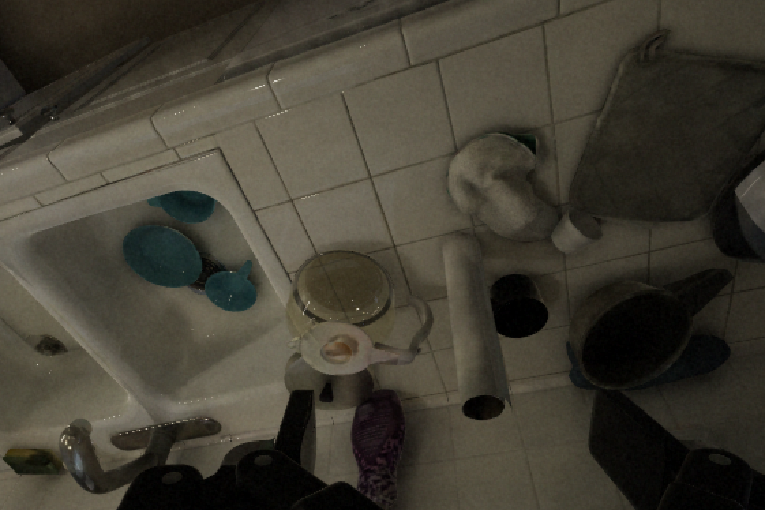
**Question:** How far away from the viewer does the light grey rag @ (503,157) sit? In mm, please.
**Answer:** Looks like 593 mm.

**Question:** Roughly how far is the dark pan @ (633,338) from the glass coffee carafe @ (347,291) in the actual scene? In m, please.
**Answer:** I get 0.470 m.

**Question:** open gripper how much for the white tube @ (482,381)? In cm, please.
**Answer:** Somewhere near 5.0 cm.

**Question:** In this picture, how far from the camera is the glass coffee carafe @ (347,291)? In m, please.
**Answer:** Depth: 0.637 m.

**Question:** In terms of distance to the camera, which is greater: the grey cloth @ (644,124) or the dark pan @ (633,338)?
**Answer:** Probably the dark pan.

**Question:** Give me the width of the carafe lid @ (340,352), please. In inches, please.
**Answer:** 4.6 in, roughly.

